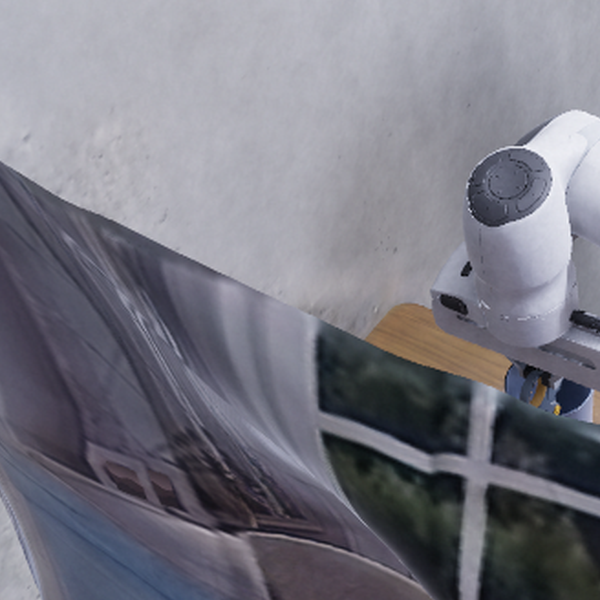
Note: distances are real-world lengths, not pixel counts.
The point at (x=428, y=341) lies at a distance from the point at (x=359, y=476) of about 1.13 m.
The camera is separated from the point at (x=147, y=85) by 1.25 m.
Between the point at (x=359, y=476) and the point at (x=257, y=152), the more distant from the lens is the point at (x=257, y=152).
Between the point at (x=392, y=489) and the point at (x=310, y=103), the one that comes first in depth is the point at (x=392, y=489).
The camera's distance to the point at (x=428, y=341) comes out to 1.72 m.
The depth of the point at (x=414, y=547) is 0.60 m.
